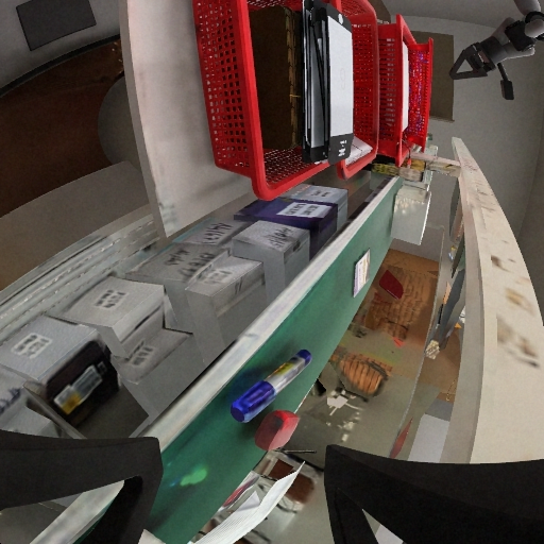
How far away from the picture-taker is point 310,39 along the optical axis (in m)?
0.180

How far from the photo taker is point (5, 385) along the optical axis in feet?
0.455

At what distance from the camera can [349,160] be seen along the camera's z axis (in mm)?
369

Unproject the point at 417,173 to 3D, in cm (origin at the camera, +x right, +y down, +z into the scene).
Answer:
(27.1, -18.4, 44.4)

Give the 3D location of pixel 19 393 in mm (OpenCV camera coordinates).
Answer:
(-200, 96, 137)

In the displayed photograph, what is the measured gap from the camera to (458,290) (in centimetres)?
49.3

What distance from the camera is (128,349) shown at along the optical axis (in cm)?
22.3

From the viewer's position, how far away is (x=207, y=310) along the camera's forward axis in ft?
0.841

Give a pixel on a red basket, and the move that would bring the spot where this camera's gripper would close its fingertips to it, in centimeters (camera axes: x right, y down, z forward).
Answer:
[250, 156], offset (-0.8, -14.8, 13.8)

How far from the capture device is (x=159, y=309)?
0.254 metres

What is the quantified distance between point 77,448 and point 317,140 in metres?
0.271

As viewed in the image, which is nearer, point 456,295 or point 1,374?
point 1,374

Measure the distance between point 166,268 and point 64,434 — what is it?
0.191 metres

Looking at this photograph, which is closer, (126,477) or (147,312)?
(126,477)

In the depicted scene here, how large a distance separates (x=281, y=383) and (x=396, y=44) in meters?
0.552

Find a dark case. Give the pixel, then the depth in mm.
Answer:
[79,391], 172 mm

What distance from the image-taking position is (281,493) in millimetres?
313

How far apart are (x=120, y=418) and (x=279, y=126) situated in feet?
1.037

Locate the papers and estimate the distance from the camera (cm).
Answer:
(226,534), 21.0 cm

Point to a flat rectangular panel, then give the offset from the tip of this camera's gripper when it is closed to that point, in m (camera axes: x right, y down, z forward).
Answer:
(343, 90), offset (0.080, -0.236, 0.159)

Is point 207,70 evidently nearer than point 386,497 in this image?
No
